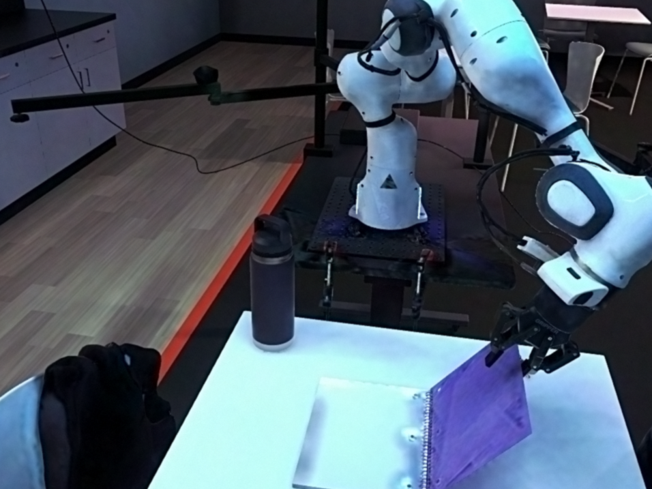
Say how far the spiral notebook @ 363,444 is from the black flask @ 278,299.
32 centimeters
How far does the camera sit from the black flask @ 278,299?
126 centimeters
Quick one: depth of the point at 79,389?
114 centimeters
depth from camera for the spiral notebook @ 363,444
108 centimeters
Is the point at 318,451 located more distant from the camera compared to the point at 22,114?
no
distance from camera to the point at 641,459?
109 centimeters
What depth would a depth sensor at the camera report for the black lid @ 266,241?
121 centimeters
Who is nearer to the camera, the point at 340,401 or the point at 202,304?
the point at 340,401
